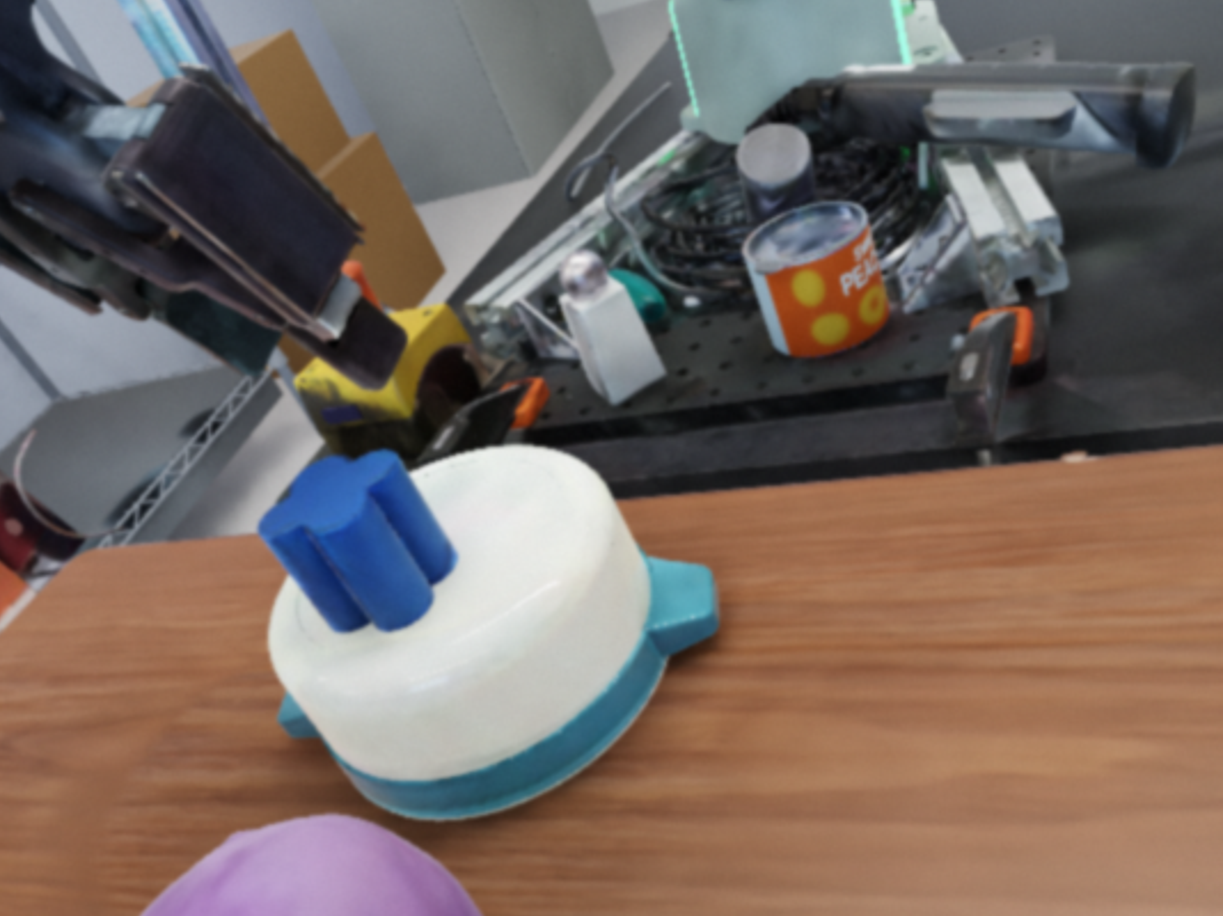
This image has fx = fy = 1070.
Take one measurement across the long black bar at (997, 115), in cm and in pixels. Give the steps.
Physical size ≈ 25.2 cm
Opposite edges: (760, 115), (1192, 115)
Size in the image = 1192 - 760 = 432 px
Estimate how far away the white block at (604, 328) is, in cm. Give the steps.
Physical size ≈ 8.1 cm
Opposite edges: (569, 254), (636, 394)
Size in the image = sqrt((636 - 569)^2 + (394 - 254)^2) = 155 px
Distance = focal length * physical size / size in the image = 1070 * 8.1 / 155 = 55.9 cm
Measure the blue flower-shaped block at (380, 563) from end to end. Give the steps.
Physical size ≈ 5.8 cm
Opposite edges: (307, 467), (420, 617)
Size in the image = sqrt((420 - 307)^2 + (617 - 467)^2) = 188 px
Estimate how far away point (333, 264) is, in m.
0.278
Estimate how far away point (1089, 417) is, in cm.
46.1
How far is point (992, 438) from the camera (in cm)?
43.3
